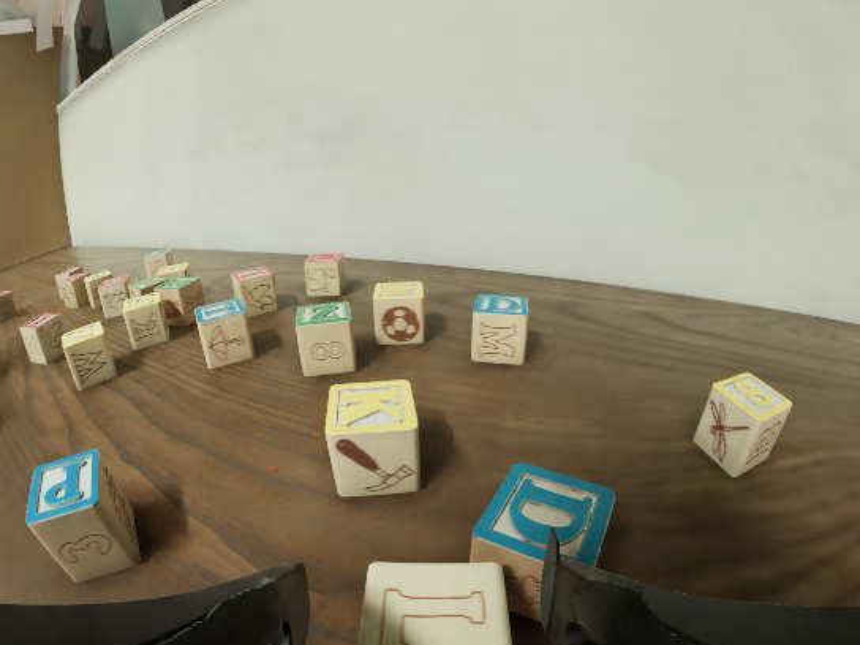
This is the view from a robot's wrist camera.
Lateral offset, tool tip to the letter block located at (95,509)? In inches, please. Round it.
Left 4 inches.

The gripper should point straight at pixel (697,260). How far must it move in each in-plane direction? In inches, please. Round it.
Right 10 inches / up 4 inches.

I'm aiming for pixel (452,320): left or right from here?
Right.

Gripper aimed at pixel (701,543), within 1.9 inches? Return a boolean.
False

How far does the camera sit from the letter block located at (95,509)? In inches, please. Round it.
3 inches.

